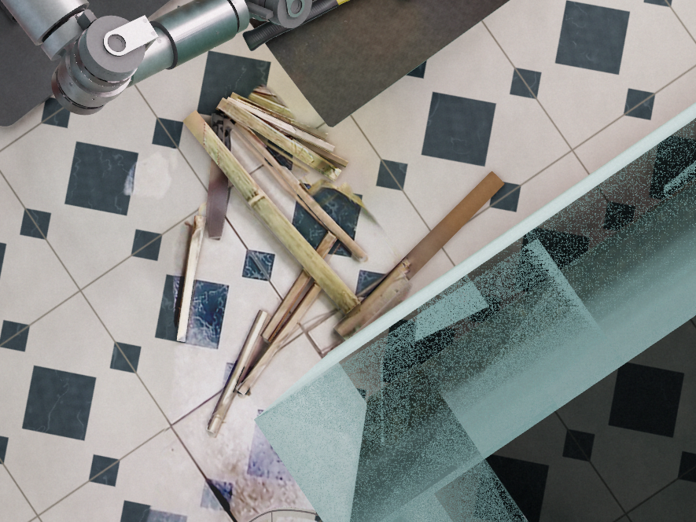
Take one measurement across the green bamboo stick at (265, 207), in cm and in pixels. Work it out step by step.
Real size ~ 47.2 cm
Endpoints: (187, 116), (352, 308)
Apparent size = sqrt((352 - 187)**2 + (308 - 116)**2) = 253 px
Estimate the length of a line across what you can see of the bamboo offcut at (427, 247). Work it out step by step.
Real size ~ 41.5 cm
Endpoints: (339, 334), (499, 177)
Apparent size = sqrt((499 - 339)**2 + (334 - 177)**2) = 224 px
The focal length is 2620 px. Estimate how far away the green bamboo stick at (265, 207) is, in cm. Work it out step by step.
Distance = focal length * real size / apparent size = 2620 * 47.2 / 253 = 488.8 cm
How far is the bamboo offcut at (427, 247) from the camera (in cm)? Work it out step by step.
Distance = focal length * real size / apparent size = 2620 * 41.5 / 224 = 485.4 cm
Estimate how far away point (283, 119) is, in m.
4.899
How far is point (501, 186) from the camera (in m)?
4.864
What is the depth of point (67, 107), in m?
3.964
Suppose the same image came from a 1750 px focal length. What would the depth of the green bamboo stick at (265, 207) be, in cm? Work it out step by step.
Distance = focal length * real size / apparent size = 1750 * 47.2 / 253 = 326.5 cm
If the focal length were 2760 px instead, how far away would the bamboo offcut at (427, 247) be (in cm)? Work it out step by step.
Distance = focal length * real size / apparent size = 2760 * 41.5 / 224 = 511.3 cm
